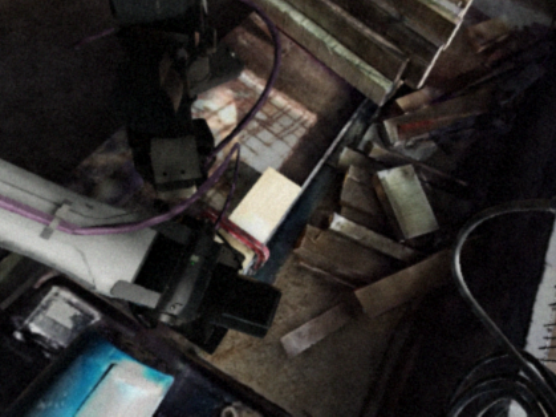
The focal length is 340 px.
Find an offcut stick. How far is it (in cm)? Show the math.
Position in the image: (380, 242)
Opposite edges: (329, 220), (415, 262)
Size in the image = √((415 - 329)² + (262 - 220)²) = 96 px
Real size ≈ 16.3 cm
Distance from the camera = focal length × real size / size in the image = 340 × 16.3 / 96 = 57.7 cm
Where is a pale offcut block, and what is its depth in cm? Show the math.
Position in the image: (408, 195)
Opposite edges: (389, 168), (419, 236)
Size in the image = √((419 - 389)² + (236 - 168)²) = 74 px
Real size ≈ 13.3 cm
Distance from the camera = focal length × real size / size in the image = 340 × 13.3 / 74 = 61.1 cm
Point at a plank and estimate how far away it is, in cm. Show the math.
Position in the image: (324, 16)
Opposite edges: (333, 38), (350, 15)
Size in the image = √((350 - 333)² + (38 - 15)²) = 29 px
Real size ≈ 5.8 cm
Distance from the camera = focal length × real size / size in the image = 340 × 5.8 / 29 = 68.0 cm
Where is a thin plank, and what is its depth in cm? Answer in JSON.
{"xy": [418, 44], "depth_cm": 62.3}
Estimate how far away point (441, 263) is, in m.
0.56
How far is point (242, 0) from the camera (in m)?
0.33
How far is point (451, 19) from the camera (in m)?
0.62
